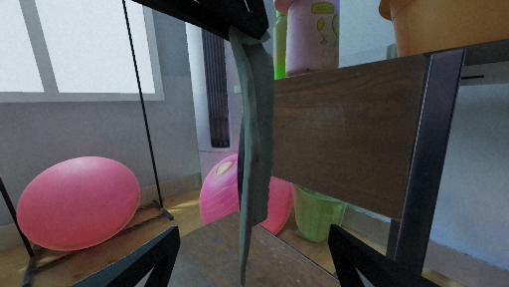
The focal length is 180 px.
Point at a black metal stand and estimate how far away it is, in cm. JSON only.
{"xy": [33, 259], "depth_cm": 83.6}
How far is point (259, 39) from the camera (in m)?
0.118
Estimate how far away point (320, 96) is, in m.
0.288
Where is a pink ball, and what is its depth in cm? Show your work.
Pixel: (109, 192)
Endpoints: (64, 161), (92, 245)
Apparent size = sqrt((92 - 64)^2 + (245 - 161)^2) = 89 px
True size: about 42.8 cm
Depth = focal length * true size / apparent size = 180 * 42.8 / 89 = 86.6 cm
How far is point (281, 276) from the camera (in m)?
0.291
